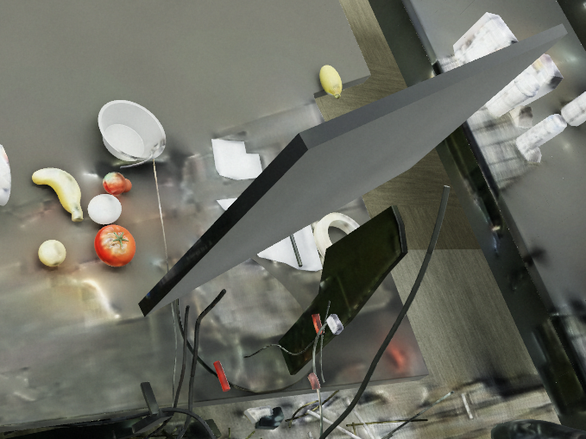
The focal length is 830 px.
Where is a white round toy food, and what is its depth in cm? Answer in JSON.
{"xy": [102, 213], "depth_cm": 119.5}
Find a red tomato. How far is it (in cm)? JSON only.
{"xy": [110, 248], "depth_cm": 116.6}
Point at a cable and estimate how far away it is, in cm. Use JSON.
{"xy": [363, 384], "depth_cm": 90.6}
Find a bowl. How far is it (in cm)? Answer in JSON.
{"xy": [129, 140], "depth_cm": 134.1}
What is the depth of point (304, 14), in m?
1.801
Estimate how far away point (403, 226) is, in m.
1.081
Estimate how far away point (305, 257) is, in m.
1.420
